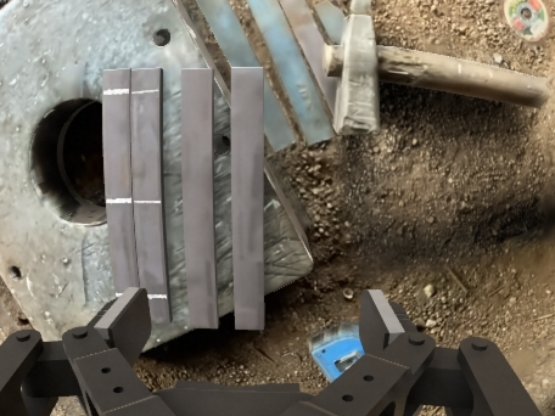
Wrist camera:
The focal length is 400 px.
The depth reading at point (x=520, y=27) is 337 millimetres.
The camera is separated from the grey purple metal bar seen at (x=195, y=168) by 303 millimetres.
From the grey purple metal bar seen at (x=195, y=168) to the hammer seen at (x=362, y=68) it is 163 millimetres.
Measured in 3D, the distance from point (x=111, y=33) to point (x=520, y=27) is 395 millimetres.
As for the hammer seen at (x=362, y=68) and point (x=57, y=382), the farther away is the hammer seen at (x=362, y=68).
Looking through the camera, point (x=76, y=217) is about 337 millimetres away.
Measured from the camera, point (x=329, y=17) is 343 millimetres away.
